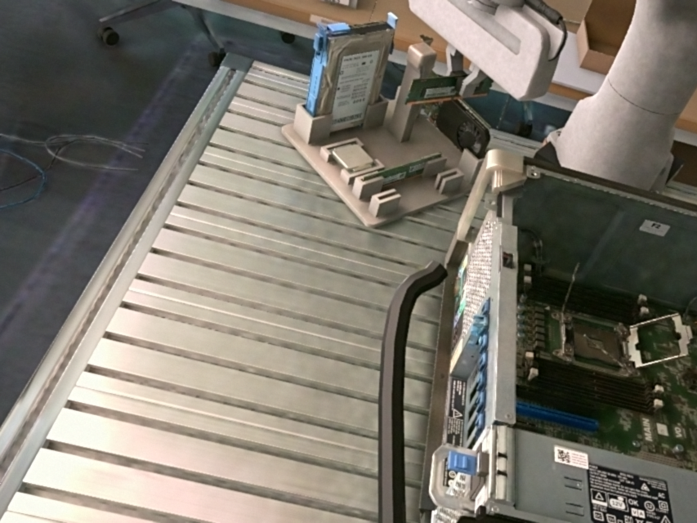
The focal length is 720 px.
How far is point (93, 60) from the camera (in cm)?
233.7
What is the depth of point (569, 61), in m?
1.49
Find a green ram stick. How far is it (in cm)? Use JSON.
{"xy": [408, 168], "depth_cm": 94.5}
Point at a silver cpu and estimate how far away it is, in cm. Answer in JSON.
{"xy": [345, 155], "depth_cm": 93.5}
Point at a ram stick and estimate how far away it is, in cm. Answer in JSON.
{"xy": [426, 91], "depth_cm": 77.5}
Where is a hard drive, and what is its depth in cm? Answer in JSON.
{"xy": [347, 78], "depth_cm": 92.9}
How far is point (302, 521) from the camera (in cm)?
61.2
